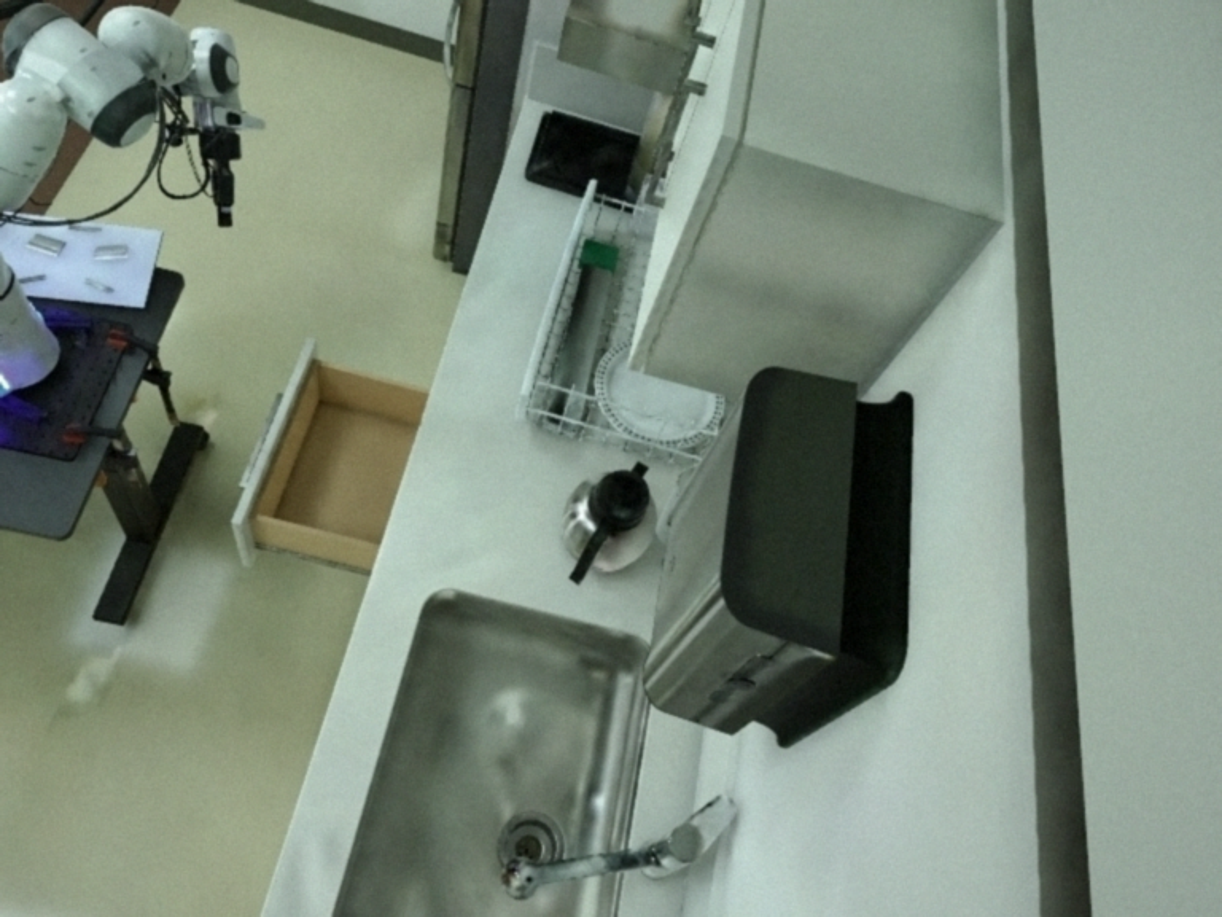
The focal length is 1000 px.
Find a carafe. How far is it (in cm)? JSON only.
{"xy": [619, 542], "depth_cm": 171.5}
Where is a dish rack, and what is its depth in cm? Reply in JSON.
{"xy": [551, 301], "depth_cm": 191.0}
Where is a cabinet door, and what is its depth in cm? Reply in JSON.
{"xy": [724, 93], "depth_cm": 113.9}
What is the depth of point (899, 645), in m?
1.062
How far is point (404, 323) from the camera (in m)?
2.978
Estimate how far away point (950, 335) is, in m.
1.166
